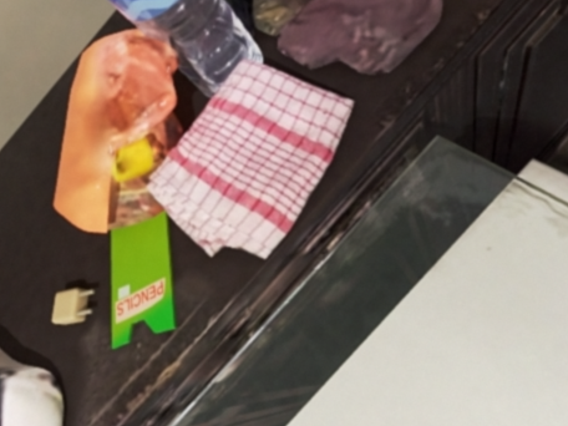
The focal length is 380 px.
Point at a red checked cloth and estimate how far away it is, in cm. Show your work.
Pixel: (253, 113)
Opposite edges: (191, 238), (312, 84)
Size in the image = sqrt((312 - 191)^2 + (238 - 84)^2) = 196 px
Physical size: about 17.1 cm
Depth = focal length * physical size / size in the image = 380 * 17.1 / 196 = 33.2 cm
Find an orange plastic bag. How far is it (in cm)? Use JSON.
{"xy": [113, 113], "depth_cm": 33.7}
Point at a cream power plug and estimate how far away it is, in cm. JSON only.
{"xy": [75, 310], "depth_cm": 37.9}
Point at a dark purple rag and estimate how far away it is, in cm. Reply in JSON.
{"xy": [378, 18], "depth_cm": 31.1}
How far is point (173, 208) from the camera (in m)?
0.337
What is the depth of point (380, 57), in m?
0.318
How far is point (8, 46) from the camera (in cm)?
60.5
